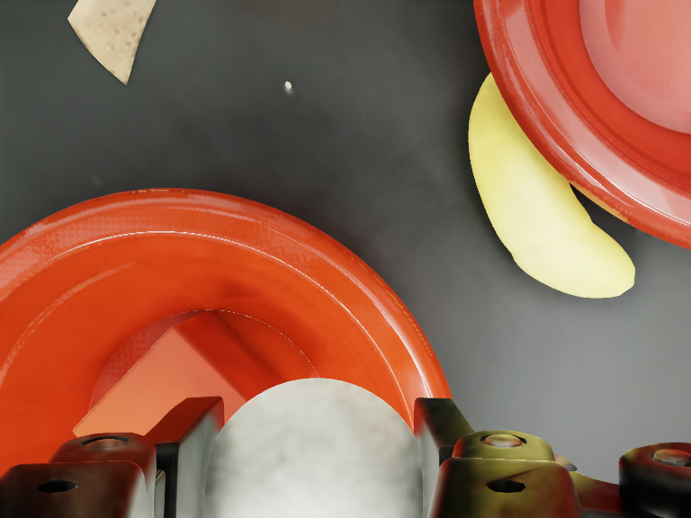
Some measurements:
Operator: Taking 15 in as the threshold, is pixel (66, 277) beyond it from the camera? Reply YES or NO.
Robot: NO
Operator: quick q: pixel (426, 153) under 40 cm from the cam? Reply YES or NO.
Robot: YES
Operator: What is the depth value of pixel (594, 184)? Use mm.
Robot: About 202 mm
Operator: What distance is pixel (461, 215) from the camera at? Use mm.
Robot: About 255 mm
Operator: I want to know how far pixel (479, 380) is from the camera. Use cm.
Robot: About 25.8 cm
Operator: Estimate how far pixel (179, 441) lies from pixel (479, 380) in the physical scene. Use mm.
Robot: About 176 mm
